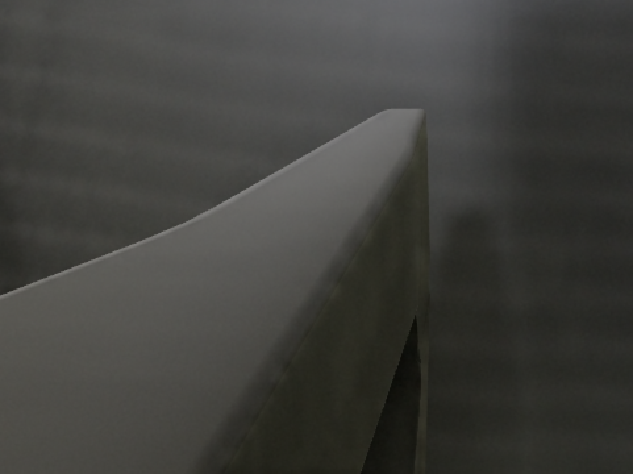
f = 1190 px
the 3d offset from hand to the spot at pixel (436, 424) in hand frame
(Unit: cm) Round it. Return JSON. Count right and down and forward as positive.
Answer: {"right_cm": -1, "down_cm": 5, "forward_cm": 3}
Distance the end effector must still advance to draw even with the spot at pixel (453, 162) in cm? Round it. Return JSON.
Answer: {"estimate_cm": 4}
The spot at pixel (453, 162): left or right of the hand? Return JSON.
Answer: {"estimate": "left"}
